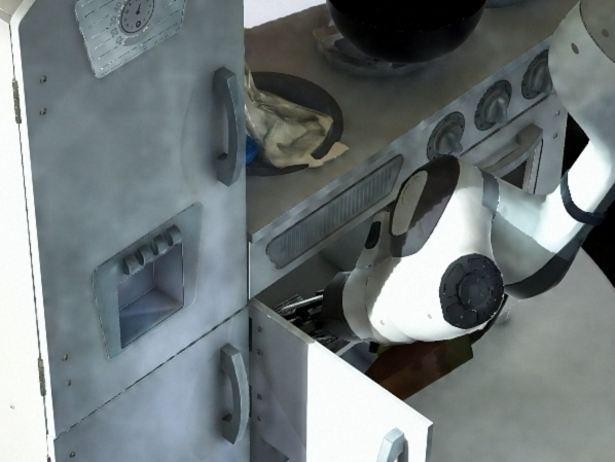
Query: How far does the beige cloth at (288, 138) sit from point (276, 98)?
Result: 0.06 metres
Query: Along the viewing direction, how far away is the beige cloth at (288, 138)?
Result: 2.36 metres
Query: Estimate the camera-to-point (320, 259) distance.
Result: 2.63 metres
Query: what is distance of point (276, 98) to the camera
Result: 2.41 metres
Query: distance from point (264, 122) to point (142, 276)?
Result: 0.22 metres
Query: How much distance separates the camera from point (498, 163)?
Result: 2.52 metres
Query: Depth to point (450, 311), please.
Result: 2.22 metres
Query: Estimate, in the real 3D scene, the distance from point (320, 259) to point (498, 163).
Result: 0.24 metres
